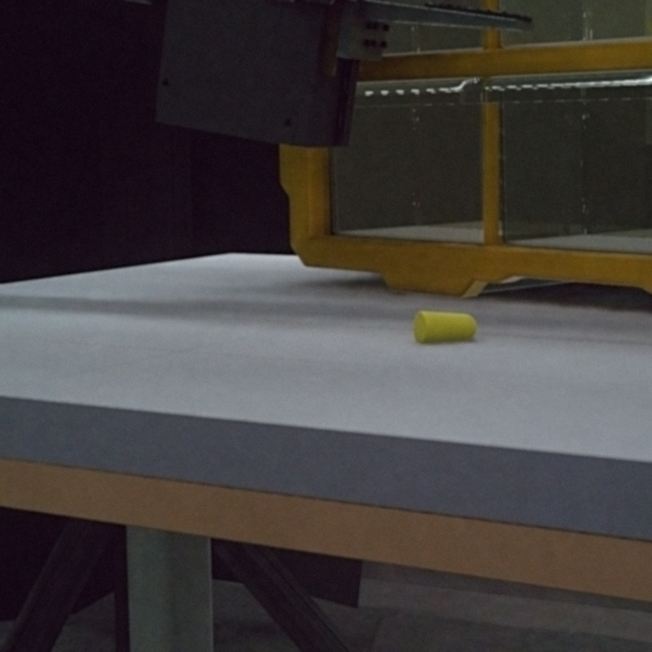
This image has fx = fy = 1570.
Operator: Estimate the distance between the camera and the surface at x=92, y=376.
Robot: 54.3cm
Operator: What is the distance between the camera and the yellow foam earplug located at x=439, y=332?
Robot: 61.0cm
Operator: Find the depth of the surface at x=106, y=592.
Robot: 222.5cm
Operator: Checking: how far is the surface at x=284, y=6 from my camera right now?
Robot: 72.2cm
Operator: Let me know the depth of the surface at x=287, y=396.
Robot: 49.7cm
